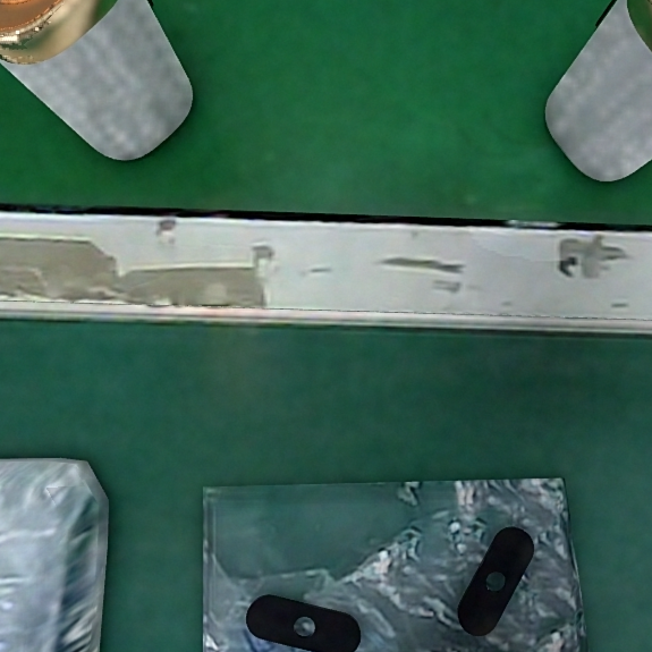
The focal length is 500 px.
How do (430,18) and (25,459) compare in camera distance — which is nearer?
(25,459)

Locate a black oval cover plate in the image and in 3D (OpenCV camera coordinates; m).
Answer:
(269, 609), at (-0.020, 0.103, 0.177)

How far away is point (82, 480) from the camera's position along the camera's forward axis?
186 millimetres

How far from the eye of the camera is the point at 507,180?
0.680 ft

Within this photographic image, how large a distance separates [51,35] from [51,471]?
137 mm

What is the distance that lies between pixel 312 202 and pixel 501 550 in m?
0.156

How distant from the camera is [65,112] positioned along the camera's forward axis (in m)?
0.178

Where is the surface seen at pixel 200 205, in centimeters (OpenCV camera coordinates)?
(-5.1, -4.9, 21.2)

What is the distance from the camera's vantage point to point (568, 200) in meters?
0.205

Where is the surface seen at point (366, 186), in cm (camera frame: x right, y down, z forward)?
(1.8, -5.8, 21.0)

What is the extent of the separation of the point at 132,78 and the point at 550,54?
0.554ft

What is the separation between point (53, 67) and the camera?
15.4 centimetres

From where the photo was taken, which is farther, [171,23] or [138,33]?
[171,23]

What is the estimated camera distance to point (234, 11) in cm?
22.1

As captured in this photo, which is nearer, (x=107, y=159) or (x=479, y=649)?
(x=479, y=649)

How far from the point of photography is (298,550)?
182 mm

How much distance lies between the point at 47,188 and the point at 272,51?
0.358ft

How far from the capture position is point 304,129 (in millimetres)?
214
